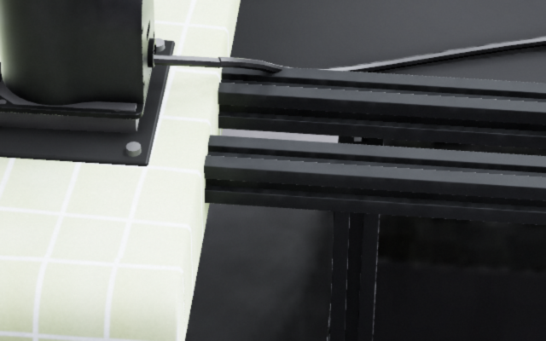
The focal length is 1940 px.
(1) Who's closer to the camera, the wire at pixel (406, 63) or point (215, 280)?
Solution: wire at pixel (406, 63)
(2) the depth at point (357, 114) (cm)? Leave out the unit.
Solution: 123
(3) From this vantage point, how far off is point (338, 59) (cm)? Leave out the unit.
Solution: 128
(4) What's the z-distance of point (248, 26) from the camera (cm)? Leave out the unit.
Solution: 131
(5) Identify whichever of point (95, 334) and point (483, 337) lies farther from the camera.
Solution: point (483, 337)
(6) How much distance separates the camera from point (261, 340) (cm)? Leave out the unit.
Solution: 182
